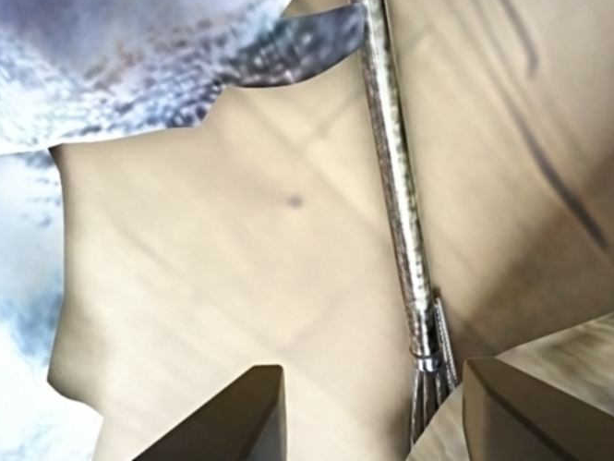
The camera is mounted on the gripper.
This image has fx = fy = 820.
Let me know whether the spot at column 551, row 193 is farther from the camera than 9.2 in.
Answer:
no
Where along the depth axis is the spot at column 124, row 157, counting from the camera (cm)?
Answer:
approx. 14.5 cm
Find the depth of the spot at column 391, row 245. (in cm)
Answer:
approx. 16.9 cm
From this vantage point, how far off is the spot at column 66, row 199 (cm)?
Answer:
approx. 14.6 cm
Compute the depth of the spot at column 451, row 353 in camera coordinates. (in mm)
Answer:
approx. 181 mm
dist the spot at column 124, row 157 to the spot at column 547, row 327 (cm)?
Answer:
approx. 10.6 cm
